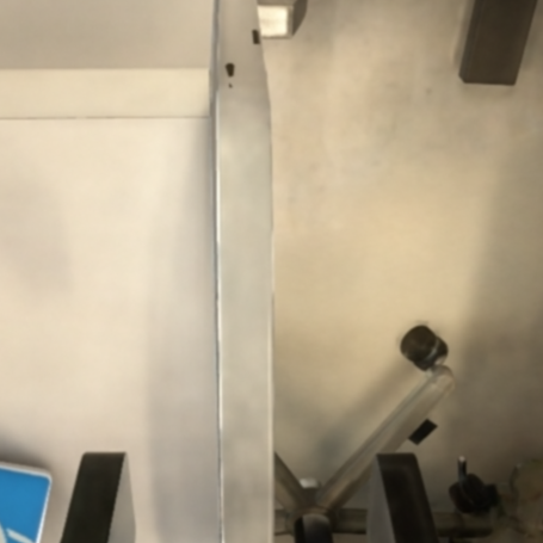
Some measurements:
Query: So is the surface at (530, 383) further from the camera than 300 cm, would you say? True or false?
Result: False
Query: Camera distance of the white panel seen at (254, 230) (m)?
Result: Approximately 0.125 m
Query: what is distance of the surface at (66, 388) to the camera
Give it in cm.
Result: Approximately 17.1 cm
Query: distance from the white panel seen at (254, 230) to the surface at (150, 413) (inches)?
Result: Approximately 2.7 in
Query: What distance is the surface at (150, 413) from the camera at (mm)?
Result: Approximately 176 mm
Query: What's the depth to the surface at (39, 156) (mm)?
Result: Approximately 139 mm
